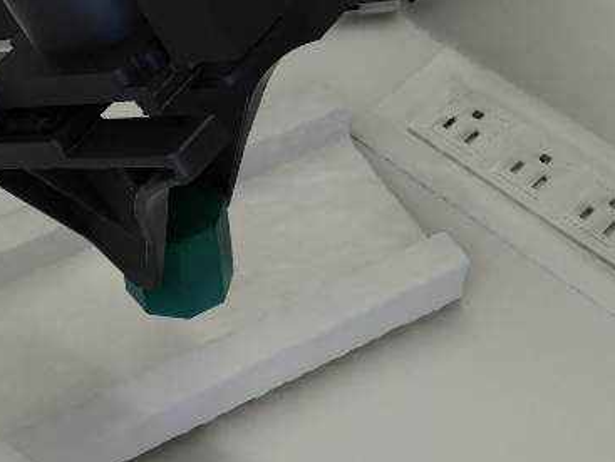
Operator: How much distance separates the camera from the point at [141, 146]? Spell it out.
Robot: forty-four centimetres
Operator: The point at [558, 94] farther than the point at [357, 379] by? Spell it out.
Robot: ten centimetres
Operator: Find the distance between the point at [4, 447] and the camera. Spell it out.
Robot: forty-four centimetres
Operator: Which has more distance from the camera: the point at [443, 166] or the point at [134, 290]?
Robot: the point at [443, 166]
